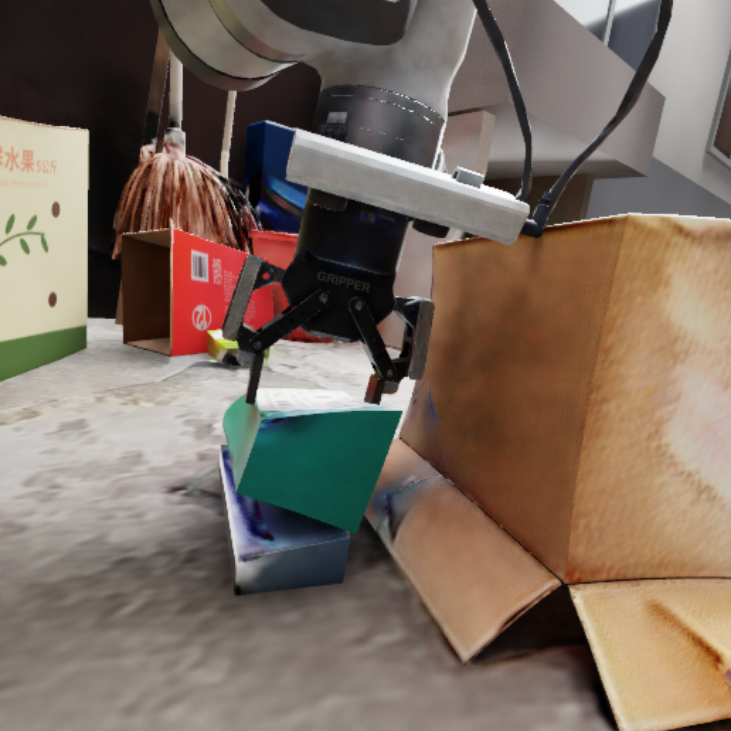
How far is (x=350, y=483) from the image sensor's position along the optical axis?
32.5 centimetres

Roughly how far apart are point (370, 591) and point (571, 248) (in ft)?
0.78

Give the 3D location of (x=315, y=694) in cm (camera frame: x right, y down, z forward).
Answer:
(-2.5, 16.0, 24.0)

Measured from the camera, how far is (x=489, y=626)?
28.1 cm

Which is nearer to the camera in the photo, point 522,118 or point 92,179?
point 522,118

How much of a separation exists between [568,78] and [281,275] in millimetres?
1182

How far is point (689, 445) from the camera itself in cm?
28.6

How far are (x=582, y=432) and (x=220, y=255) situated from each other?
850 mm

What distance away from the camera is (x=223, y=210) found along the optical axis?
123.4 cm

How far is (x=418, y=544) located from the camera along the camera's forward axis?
34.3 centimetres

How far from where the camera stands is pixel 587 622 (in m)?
0.27

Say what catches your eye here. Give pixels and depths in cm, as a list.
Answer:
- brown cardboard box [660,432]: 27.8 cm

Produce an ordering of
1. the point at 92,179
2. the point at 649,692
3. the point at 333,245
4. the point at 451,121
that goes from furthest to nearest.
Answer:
1. the point at 451,121
2. the point at 92,179
3. the point at 333,245
4. the point at 649,692

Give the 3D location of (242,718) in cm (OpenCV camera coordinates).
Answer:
(-5.5, 15.9, 22.1)

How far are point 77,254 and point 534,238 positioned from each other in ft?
2.42

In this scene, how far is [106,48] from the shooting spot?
1114 mm

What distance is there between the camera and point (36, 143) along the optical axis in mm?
632

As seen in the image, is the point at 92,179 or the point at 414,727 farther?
the point at 92,179
